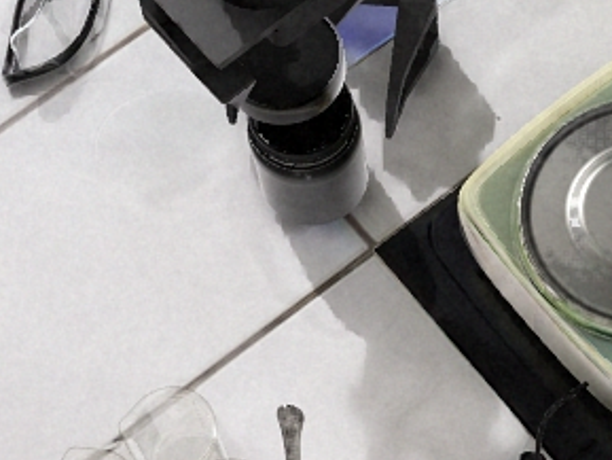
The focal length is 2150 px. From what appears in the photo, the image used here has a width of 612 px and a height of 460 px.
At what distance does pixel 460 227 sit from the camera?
1.224 m

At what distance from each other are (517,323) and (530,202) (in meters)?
0.080

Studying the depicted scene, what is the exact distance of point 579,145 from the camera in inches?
46.73

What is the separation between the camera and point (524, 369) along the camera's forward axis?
1207 millimetres

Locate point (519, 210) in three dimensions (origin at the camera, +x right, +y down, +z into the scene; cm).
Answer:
(11.7, -1.0, 117.2)

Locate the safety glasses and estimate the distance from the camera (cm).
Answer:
(45, 51), 129.4 cm

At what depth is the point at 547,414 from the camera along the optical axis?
1.164 metres

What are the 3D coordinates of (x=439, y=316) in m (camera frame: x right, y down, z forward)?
(0.076, 0.049, 1.224)

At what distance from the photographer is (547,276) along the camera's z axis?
115.7cm

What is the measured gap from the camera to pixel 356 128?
118.9 centimetres

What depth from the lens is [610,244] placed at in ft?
3.800

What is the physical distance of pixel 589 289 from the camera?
1153 millimetres
